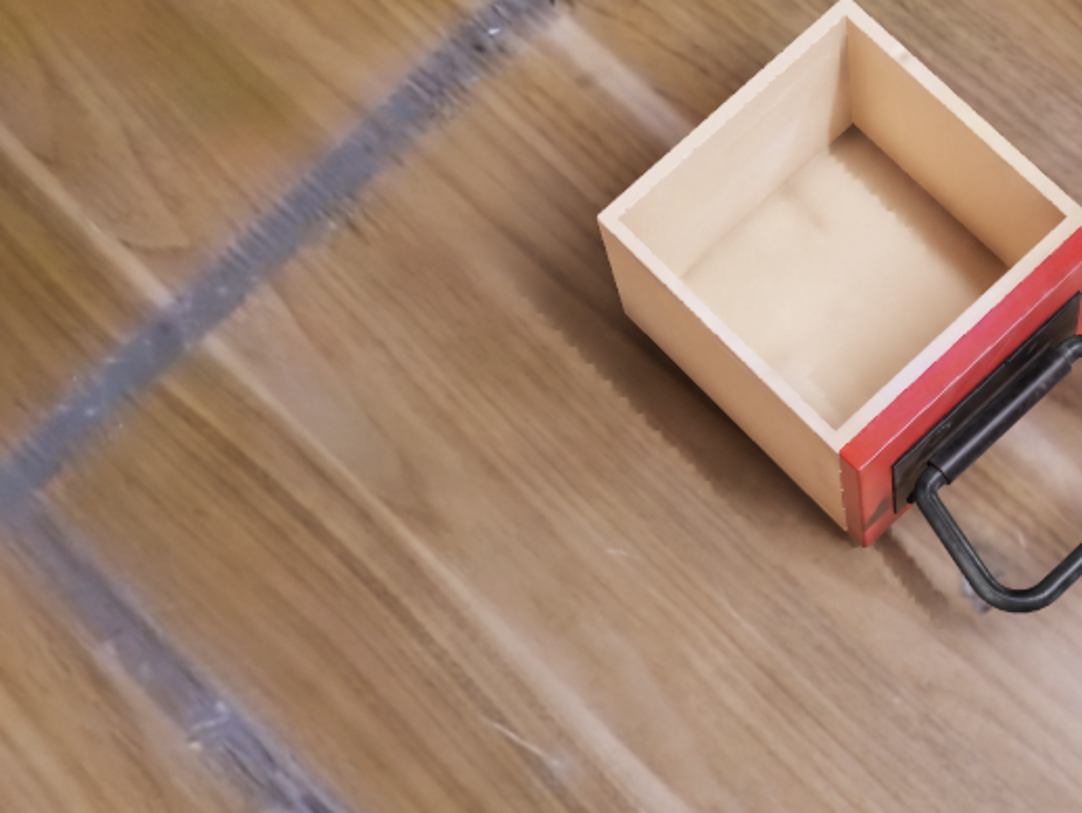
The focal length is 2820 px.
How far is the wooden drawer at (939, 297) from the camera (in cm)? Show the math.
True span ≈ 13.3 cm
Edges: (776, 461), (1053, 184)
Span in pixels = √((1053 - 776)² + (461 - 184)²) = 392 px
Depth = focal length · true span / span in pixels = 2820 · 13.3 / 392 = 95.7 cm
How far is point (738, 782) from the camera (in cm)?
93.1
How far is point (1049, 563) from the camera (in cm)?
94.7
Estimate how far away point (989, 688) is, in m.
0.934
